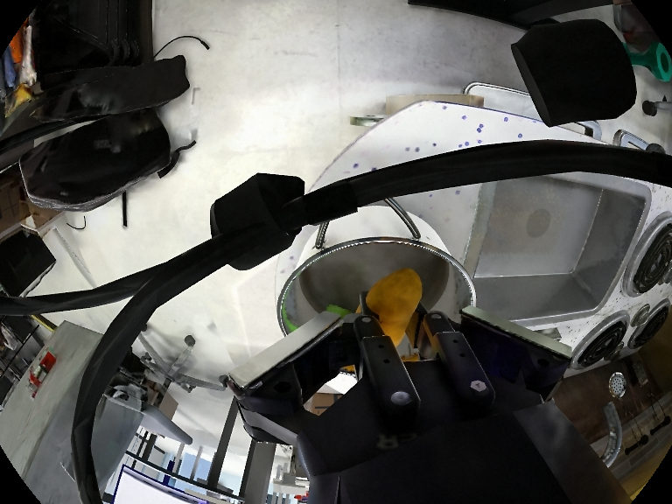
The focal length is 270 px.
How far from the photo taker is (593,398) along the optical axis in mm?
269

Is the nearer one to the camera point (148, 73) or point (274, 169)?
point (148, 73)

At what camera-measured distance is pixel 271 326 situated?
1.12 meters

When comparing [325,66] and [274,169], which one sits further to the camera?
[274,169]

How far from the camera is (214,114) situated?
656 millimetres

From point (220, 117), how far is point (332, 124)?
33.2cm

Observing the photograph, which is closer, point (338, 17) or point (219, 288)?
point (338, 17)

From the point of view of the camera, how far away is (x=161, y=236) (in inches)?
35.62

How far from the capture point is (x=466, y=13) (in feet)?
1.44

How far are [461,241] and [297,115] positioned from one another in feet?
2.04

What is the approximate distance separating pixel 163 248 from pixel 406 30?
3.711ft

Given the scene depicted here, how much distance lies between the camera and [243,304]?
3.482 ft

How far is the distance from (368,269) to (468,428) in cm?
18.0

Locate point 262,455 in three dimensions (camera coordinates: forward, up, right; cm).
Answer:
(115.6, -114.0, -40.9)

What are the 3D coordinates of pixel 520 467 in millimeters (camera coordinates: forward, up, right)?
(23, -32, 27)

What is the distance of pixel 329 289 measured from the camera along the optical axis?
22.8 cm

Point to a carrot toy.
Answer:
(394,299)

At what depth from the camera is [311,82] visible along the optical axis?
0.60 meters
